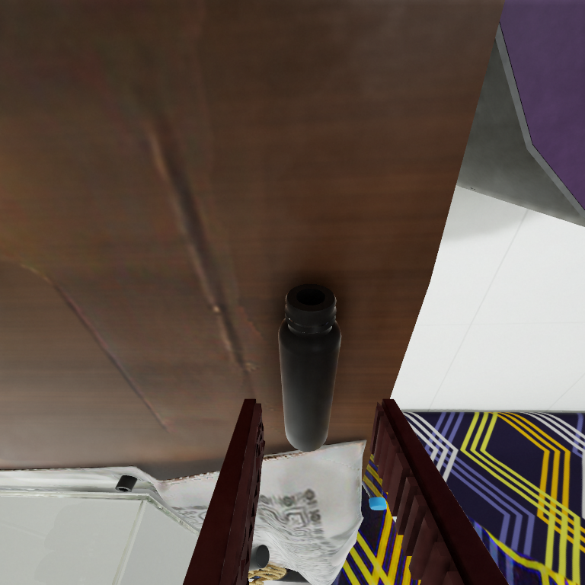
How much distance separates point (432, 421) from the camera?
776 mm

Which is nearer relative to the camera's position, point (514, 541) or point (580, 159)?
point (580, 159)

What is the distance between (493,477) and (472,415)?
0.556 feet

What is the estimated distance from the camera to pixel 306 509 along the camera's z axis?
165 mm

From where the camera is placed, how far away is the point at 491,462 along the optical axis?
0.70 metres

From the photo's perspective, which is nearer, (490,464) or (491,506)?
(491,506)

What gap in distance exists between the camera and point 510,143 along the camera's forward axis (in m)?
0.15

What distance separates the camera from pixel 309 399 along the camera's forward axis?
0.09 m

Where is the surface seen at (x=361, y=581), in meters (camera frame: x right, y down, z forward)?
(0.157, 0.659, 0.525)

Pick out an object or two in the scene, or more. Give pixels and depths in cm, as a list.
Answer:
- black bottle [309, 322]: 7.1 cm

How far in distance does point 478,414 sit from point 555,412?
0.27 m

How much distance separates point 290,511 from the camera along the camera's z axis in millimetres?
167

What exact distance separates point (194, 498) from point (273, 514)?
62 mm

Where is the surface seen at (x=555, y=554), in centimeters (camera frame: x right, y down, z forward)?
(62.0, 61.6, 54.2)

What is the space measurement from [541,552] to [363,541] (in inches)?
16.21

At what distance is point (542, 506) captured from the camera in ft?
2.00

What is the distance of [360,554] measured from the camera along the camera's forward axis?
557 millimetres

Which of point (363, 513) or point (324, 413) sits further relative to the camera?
point (363, 513)
